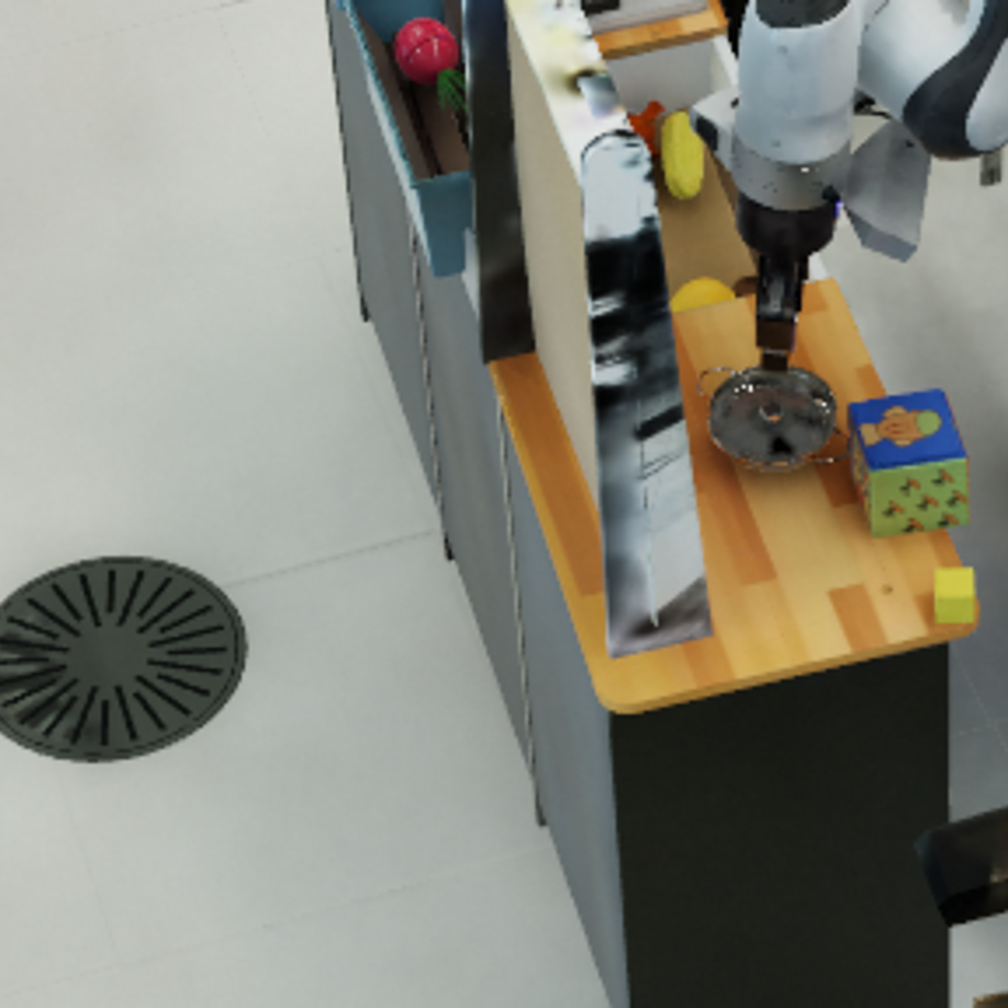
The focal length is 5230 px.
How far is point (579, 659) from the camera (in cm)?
410.3
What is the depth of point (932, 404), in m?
3.994
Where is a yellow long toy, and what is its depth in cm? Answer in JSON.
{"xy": [684, 176], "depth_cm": 440.0}
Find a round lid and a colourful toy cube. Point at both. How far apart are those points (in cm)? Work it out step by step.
Round lid: pixel (757, 435), depth ≈ 404.8 cm
Colourful toy cube: pixel (908, 432), depth ≈ 397.5 cm
Gap in the image plane ≈ 11.1 cm
Depth gap = 404.8 - 397.5 = 7.3 cm
Distance = √(gap in the image plane² + depth gap²) = √(11.1² + 7.3²) = 13.3 cm
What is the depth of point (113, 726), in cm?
469.7
